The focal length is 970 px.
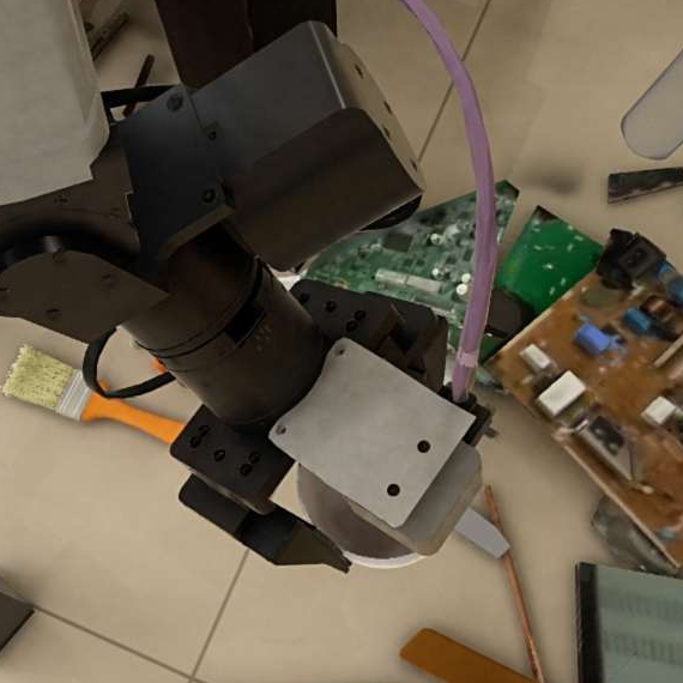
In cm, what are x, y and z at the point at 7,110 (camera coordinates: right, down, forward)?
(-7.9, -5.4, 22.7)

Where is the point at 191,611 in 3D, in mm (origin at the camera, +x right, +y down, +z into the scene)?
(-108, 195, 683)

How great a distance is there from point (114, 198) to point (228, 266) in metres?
0.09

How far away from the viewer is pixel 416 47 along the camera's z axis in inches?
33.73

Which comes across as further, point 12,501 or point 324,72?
point 12,501

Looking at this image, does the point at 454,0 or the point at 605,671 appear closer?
the point at 605,671

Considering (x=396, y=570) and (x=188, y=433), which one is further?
(x=396, y=570)

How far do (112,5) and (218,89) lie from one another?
0.64m

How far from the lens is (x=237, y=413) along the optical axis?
384 millimetres

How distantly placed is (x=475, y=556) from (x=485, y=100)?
0.39m

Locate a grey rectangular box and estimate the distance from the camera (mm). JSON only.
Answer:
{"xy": [674, 666], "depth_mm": 640}

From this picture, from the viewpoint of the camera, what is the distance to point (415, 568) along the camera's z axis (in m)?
0.69

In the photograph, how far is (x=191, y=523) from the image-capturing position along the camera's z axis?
2.320 feet

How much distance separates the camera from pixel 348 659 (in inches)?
26.23

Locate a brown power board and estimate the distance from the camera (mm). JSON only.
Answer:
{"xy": [614, 354], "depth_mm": 702}

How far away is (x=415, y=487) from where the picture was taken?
1.158 feet

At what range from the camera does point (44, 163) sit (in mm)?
242

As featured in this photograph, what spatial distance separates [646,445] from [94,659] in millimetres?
418

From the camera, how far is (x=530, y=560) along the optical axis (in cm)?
68.7
